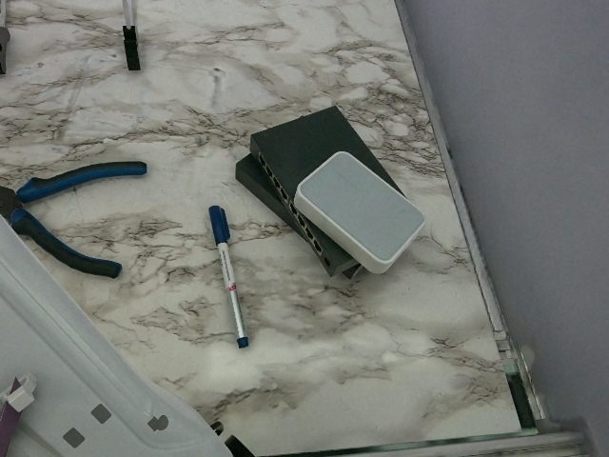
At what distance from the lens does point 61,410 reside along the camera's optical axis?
0.147 metres

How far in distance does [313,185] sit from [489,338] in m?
0.225

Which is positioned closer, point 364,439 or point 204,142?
point 364,439

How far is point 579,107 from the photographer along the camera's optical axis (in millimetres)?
391

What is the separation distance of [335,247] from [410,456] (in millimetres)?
183

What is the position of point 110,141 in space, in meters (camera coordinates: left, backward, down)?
(0.204, -0.475, -0.092)

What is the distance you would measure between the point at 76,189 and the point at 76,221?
36 mm

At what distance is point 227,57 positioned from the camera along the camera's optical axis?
22.10 inches

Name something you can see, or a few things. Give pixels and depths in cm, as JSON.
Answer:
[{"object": "marker", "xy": [235, 301], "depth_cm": 40.0}, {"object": "small network switch", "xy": [383, 236], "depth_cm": 37.8}, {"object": "dark grey network switch", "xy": [245, 168], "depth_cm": 45.0}, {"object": "stand", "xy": [131, 52], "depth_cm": 51.3}, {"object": "pliers", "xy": [49, 241], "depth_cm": 39.4}]

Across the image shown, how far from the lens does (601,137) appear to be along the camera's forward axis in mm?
370

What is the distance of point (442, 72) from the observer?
0.630 m

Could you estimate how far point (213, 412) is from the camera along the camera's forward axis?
14.30 inches

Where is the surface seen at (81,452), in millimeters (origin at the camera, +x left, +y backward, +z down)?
(76, -153, 76)

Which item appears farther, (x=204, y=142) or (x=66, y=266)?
(x=204, y=142)

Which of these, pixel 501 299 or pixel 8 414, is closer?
pixel 8 414

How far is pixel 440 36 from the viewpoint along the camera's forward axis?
2.085 ft

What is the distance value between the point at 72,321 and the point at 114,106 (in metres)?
0.409

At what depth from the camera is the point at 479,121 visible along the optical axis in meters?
0.540
